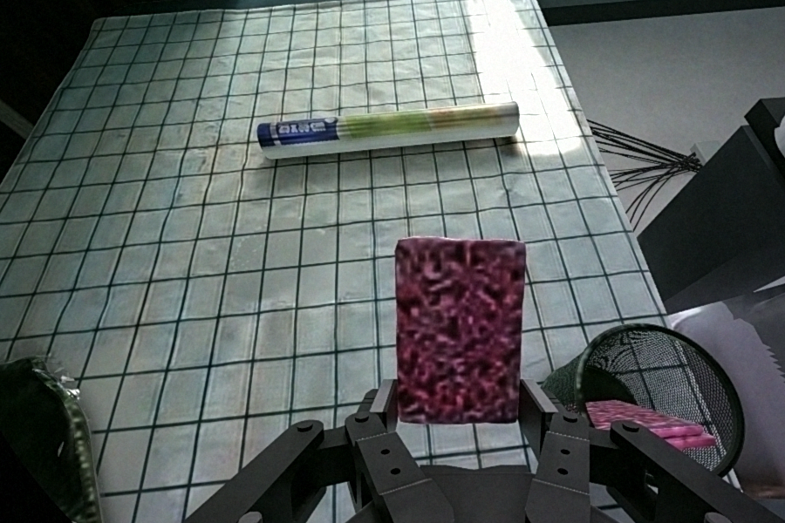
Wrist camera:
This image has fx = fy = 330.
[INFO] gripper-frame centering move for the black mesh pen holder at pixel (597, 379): right: 5.0 in / down: 1.4 in
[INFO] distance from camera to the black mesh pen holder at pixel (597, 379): 11.1 in
